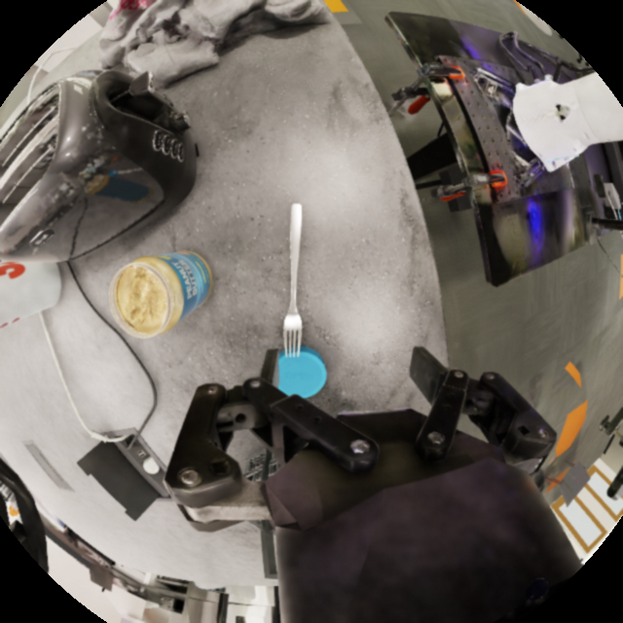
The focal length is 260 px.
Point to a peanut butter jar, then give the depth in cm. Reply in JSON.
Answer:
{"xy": [176, 283], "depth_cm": 20.2}

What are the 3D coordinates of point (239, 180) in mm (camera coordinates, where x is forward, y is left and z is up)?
(274, 86, 158)

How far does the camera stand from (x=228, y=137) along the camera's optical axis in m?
0.257

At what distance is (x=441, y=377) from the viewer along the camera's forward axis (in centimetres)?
11.9

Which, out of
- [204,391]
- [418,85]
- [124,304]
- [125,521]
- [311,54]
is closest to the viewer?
[204,391]

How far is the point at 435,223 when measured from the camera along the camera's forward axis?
4.069 ft

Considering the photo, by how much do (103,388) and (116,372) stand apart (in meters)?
0.061

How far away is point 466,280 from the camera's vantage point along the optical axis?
1.342 m

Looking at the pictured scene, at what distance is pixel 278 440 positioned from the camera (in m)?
0.090

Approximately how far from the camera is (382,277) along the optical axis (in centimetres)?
31.9

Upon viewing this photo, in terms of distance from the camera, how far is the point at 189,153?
0.742 feet

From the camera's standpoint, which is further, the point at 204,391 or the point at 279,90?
the point at 279,90

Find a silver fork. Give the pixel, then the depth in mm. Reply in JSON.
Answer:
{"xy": [289, 319], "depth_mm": 321}

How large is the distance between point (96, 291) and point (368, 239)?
40.0 centimetres

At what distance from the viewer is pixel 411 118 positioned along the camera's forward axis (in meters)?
1.067

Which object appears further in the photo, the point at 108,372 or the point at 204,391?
the point at 108,372

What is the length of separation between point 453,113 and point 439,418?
1.594 ft

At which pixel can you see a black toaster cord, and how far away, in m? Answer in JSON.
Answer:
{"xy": [129, 439], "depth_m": 0.376}

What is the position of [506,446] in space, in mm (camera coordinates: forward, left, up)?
(69, -75, -52)

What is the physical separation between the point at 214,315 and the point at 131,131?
23.7 cm
